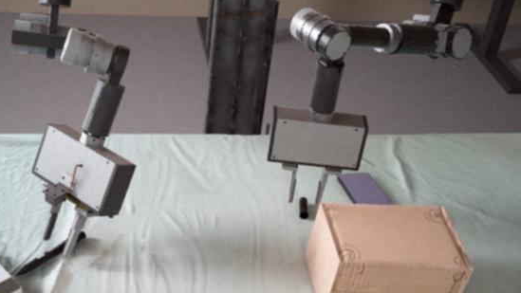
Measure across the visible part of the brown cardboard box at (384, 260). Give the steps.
Physical size ≈ 24.8 cm
Endpoints: (306, 260), (470, 260)
Apparent size = 470 - 306 = 164 px
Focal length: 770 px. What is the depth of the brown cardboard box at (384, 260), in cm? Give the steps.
Depth = focal length × physical size / apparent size = 770 × 24.8 / 164 = 116.4 cm
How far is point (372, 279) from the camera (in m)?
1.12
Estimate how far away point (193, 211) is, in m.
1.34
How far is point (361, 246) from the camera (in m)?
1.13
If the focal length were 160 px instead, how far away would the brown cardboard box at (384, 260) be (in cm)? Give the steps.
Depth = focal length × physical size / apparent size = 160 × 24.8 / 164 = 24.2 cm
